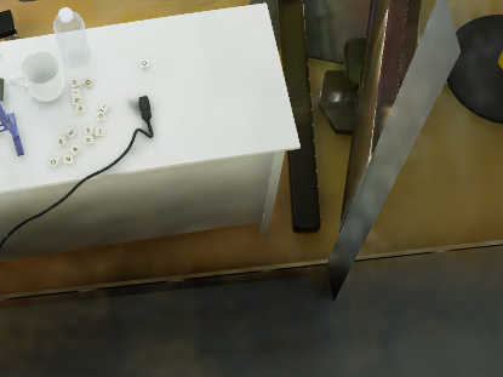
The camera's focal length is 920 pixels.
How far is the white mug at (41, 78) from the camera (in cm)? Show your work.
Physical size ≈ 10.8 cm
Edge pixels: (23, 61), (59, 95)
Apparent size = sqrt((59 - 23)^2 + (95 - 61)^2) = 50 px
Depth = focal length * physical size / apparent size = 920 * 10.8 / 50 = 198.7 cm
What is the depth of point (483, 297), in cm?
238.1
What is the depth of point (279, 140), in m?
1.94
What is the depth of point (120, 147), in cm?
195.9
